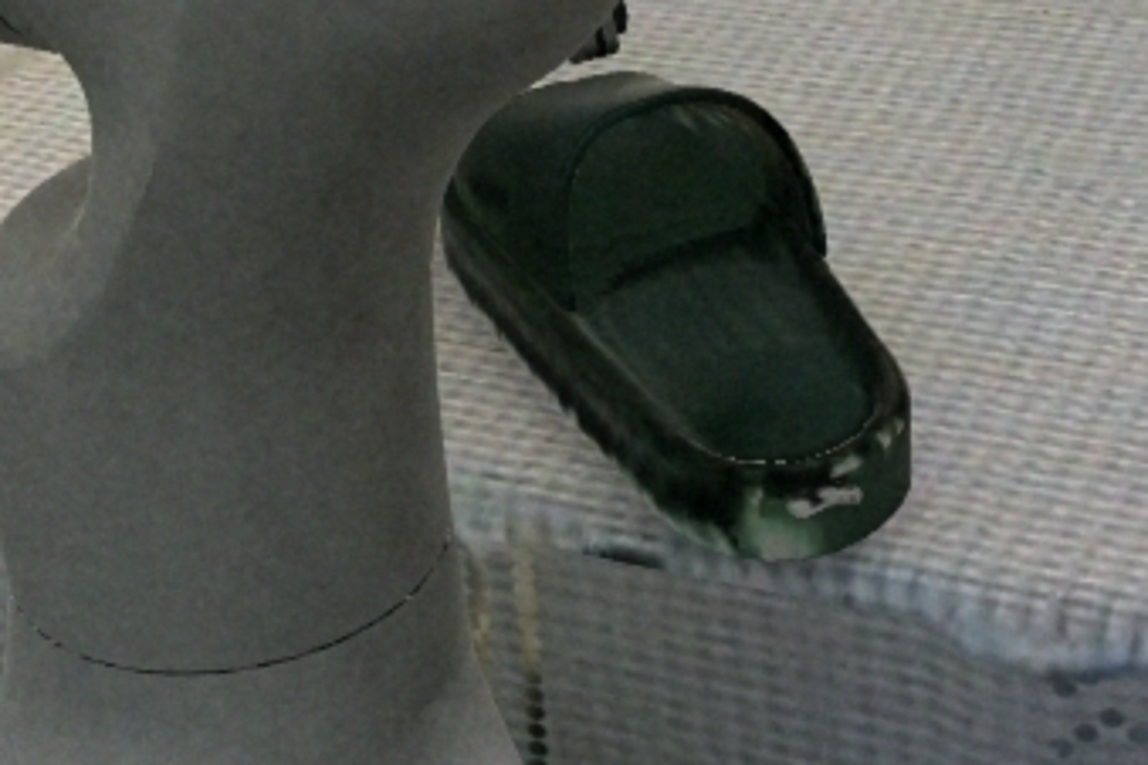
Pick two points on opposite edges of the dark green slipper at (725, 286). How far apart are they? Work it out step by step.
True span ~ 11.5 cm
Opposite edges: (571, 419), (819, 206)
Span in the image = sqrt((819 - 571)**2 + (419 - 206)**2) = 327 px
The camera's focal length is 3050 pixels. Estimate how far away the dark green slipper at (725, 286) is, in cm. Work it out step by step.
Depth = focal length * true span / span in the image = 3050 * 11.5 / 327 = 107.3 cm
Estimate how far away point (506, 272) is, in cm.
106.6
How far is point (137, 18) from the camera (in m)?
0.61
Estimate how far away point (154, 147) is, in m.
0.62
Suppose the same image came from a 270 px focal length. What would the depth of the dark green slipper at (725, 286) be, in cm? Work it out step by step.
Depth = focal length * true span / span in the image = 270 * 11.5 / 327 = 9.5 cm
